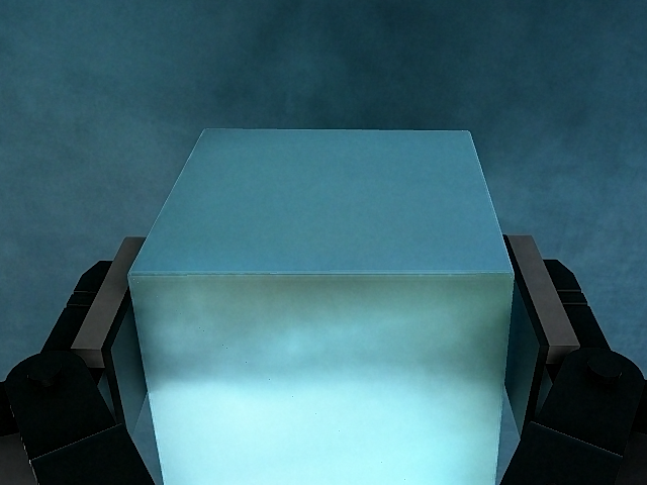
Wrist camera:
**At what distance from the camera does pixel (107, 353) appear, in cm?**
Approx. 11.9 centimeters.

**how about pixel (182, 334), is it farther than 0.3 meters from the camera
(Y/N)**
N.

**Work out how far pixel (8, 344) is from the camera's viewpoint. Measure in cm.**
Approx. 33.5 centimeters.

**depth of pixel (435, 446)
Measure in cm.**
Approx. 14.6 centimeters.

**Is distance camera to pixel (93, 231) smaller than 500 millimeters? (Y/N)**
Y.

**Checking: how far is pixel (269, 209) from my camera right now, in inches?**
Approx. 5.8 inches.

